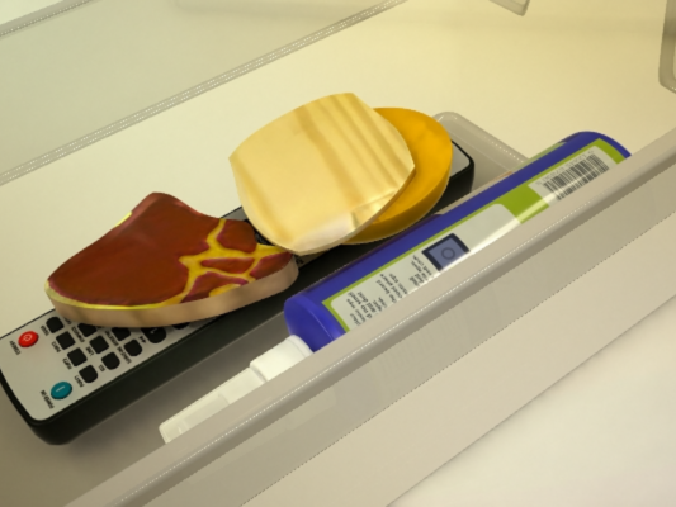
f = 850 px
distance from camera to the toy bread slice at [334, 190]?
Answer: 12.5 in
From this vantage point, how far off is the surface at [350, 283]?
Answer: 11.1 in
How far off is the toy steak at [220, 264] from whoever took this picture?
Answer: 12.2 in
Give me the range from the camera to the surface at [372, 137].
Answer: 13.1 in
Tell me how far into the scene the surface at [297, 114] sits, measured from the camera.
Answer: 14.0 in
